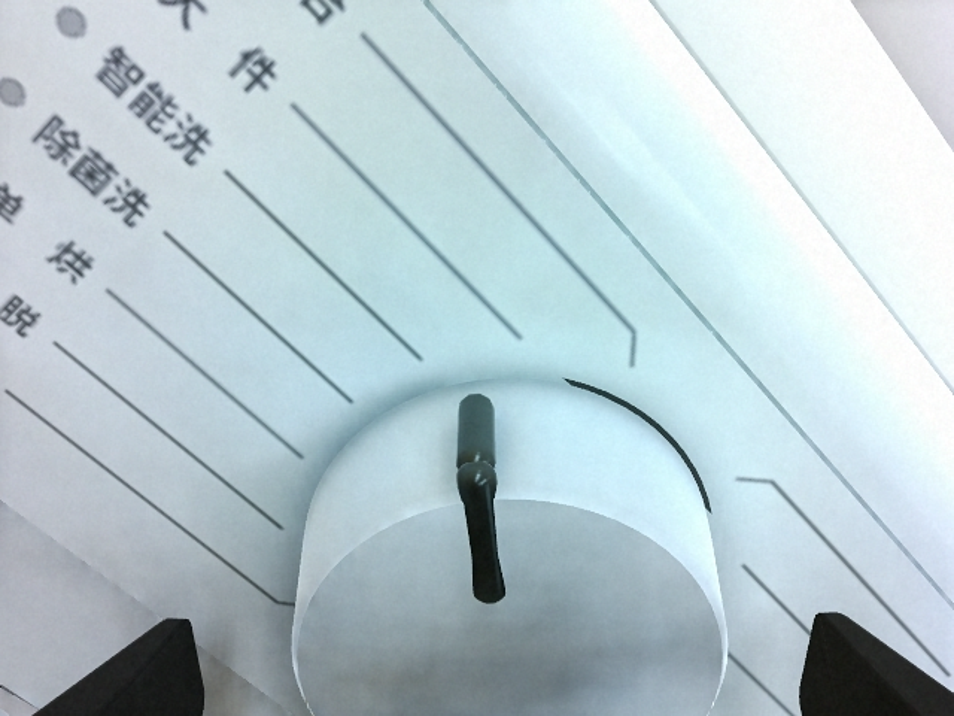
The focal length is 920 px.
Pointing the fingers straight at the spot at (868, 367) calls for a shift of 4.7 cm right and 2.7 cm up.
The gap from the gripper tips to the spot at (190, 506) is around 4.5 cm.
Compared with the jaws, the spot at (173, 263) is off to the left.
In the gripper's forward direction, the gap from the tips to the spot at (173, 263) measures 1.7 cm.
The spot at (868, 367) lies ahead of the gripper tips, along the gripper axis, by 2.4 cm.
